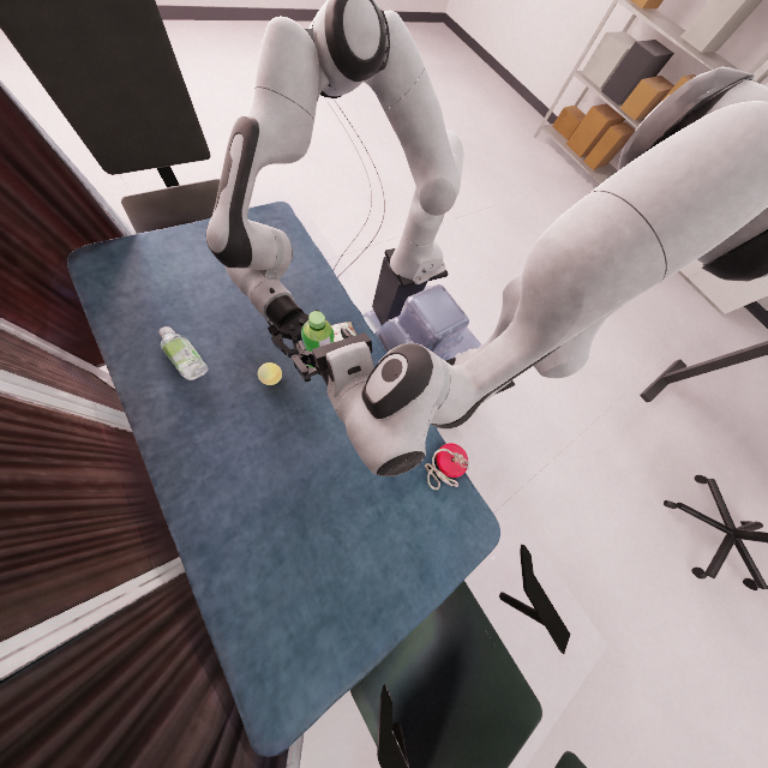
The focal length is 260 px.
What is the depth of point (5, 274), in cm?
80.8
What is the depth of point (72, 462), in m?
0.65
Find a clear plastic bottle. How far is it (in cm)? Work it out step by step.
Pixel: (178, 353)
Endpoints: (165, 332), (199, 376)
Size in the image = sqrt((199 - 165)**2 + (376 - 332)**2) = 56 px
Physical size ~ 14.9 cm
Distance = focal length * physical size / size in the image = 260 * 14.9 / 56 = 69.2 cm
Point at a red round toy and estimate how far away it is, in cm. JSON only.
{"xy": [443, 466], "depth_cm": 77.1}
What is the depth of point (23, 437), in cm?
56.6
